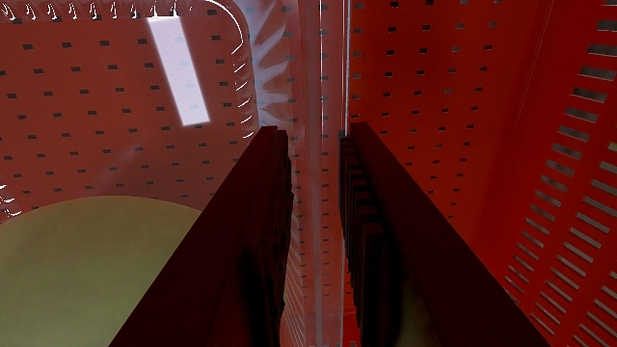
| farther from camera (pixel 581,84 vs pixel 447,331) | Pixel 581,84. |
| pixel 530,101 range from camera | 0.128 metres. |
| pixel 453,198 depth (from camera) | 0.146 metres. |
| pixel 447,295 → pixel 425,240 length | 0.007 metres. |
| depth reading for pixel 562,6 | 0.111 metres. |
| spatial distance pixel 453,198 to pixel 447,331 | 0.135 metres. |
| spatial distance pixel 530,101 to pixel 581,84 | 0.019 metres. |
